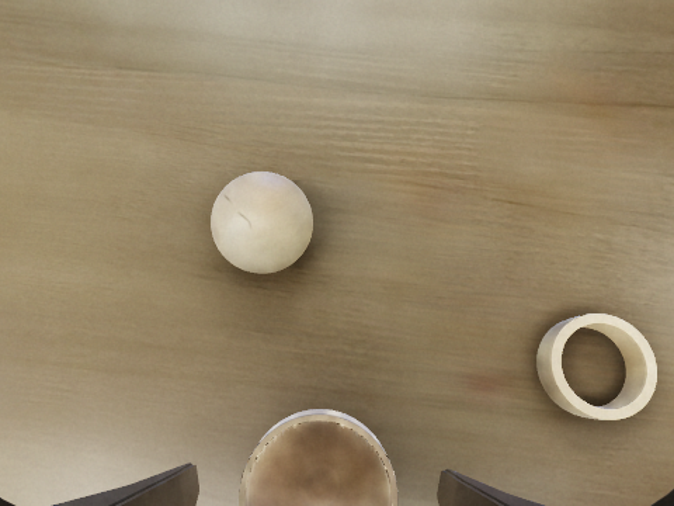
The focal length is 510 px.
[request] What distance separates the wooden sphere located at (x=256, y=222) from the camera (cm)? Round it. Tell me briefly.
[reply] Close to 19 cm.
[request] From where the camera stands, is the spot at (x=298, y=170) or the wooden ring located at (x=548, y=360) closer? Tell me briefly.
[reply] The wooden ring located at (x=548, y=360), I think.
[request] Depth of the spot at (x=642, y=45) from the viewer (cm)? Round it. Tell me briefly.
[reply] About 26 cm.
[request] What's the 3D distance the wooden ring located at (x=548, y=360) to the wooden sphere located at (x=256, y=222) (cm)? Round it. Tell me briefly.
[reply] Approximately 13 cm.
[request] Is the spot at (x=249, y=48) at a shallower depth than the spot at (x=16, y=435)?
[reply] Nope
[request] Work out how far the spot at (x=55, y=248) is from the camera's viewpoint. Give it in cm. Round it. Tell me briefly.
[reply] Roughly 22 cm.
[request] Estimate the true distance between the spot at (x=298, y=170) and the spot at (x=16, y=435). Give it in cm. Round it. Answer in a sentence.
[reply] My estimate is 16 cm.
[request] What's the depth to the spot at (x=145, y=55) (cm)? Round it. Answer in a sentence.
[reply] I'd estimate 25 cm.
